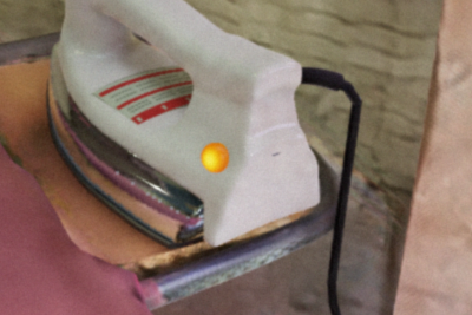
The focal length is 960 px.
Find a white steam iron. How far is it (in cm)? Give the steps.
Location: (113, 117)
Opposite edges: (110, 210), (219, 29)
Size in pixels = √((219 − 110)² + (210 − 29)²) = 211 px
Actual size ≈ 12.3 cm
Depth = focal length × actual size ÷ size in pixels = 960 × 12.3 ÷ 211 = 56.0 cm
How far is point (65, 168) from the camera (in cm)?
58.7
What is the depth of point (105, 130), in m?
0.552
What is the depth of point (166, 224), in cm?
52.4
